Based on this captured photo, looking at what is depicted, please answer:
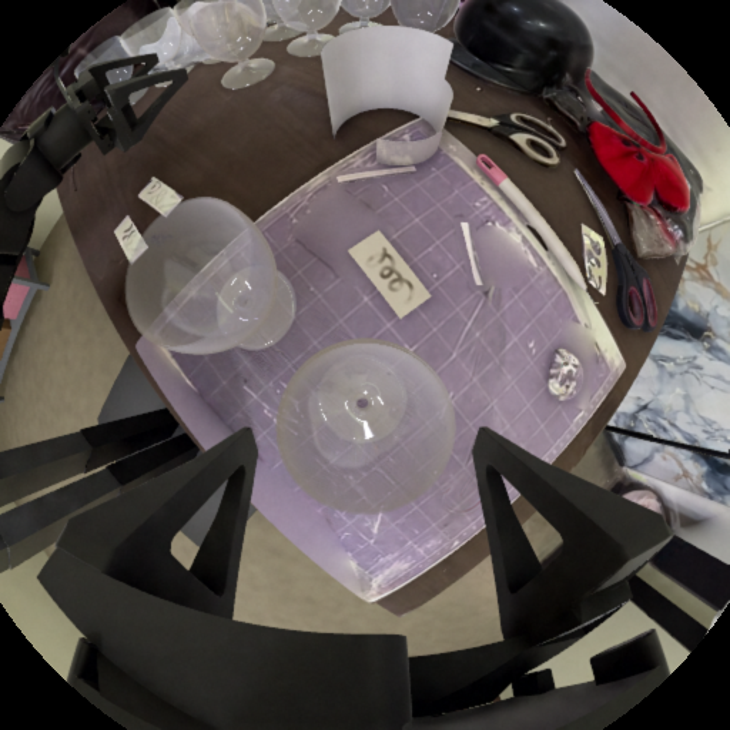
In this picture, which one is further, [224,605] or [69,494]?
[69,494]

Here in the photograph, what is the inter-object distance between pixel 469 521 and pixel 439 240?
0.777ft

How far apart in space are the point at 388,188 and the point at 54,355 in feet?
5.833

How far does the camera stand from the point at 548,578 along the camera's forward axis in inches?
2.09

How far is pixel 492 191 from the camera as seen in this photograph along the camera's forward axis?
222 mm

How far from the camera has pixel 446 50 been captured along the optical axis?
12.8 centimetres

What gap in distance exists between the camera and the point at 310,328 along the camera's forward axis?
219mm

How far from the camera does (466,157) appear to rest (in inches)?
8.69

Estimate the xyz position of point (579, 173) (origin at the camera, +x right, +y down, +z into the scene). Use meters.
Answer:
(0.232, -0.207, 0.218)

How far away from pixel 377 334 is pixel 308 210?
116 millimetres

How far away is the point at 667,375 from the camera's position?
52.9cm

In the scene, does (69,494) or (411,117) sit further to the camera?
(69,494)

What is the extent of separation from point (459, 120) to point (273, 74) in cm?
21.8

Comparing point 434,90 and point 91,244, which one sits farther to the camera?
point 91,244

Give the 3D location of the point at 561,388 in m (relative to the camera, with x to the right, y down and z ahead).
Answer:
(0.167, 0.020, 0.217)

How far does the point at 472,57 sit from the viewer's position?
21.3cm

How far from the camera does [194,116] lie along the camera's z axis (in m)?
0.215
